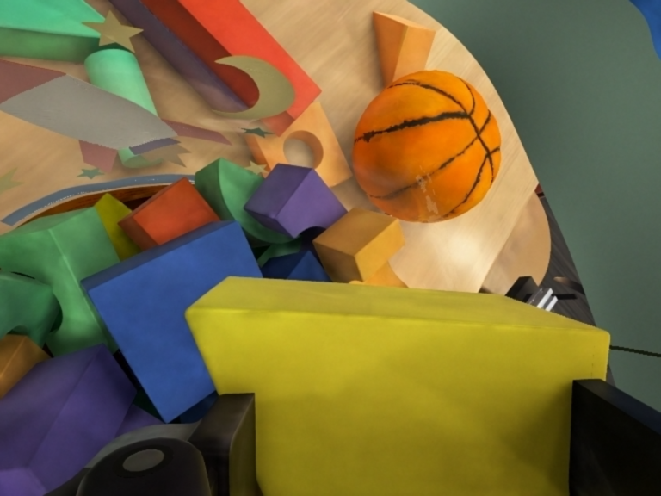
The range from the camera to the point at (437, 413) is 0.066 meters.
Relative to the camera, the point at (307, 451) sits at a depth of 0.064 meters.
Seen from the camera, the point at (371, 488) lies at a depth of 0.066 meters.
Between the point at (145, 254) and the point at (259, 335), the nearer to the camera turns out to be the point at (259, 335).
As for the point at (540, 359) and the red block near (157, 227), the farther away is the red block near (157, 227).
